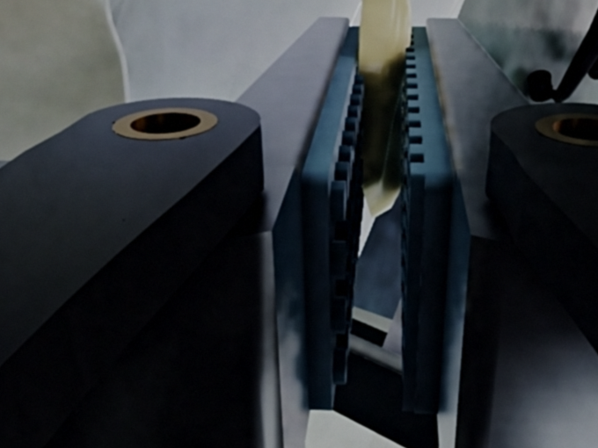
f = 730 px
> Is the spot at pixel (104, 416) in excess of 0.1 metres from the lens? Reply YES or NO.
NO
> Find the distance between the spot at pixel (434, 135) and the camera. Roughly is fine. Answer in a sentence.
The camera sees the spot at pixel (434, 135) at a depth of 0.06 metres.
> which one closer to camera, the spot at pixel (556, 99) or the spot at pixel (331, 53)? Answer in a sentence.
In this photo, of the spot at pixel (556, 99) and the spot at pixel (331, 53), the one closer to the camera is the spot at pixel (331, 53).
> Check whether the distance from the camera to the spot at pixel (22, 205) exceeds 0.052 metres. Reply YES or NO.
NO
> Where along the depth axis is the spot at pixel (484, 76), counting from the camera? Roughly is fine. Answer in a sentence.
In camera coordinates, the spot at pixel (484, 76) has a depth of 0.07 metres.
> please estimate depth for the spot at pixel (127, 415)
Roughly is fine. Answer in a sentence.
The spot at pixel (127, 415) has a depth from the camera of 0.05 metres.
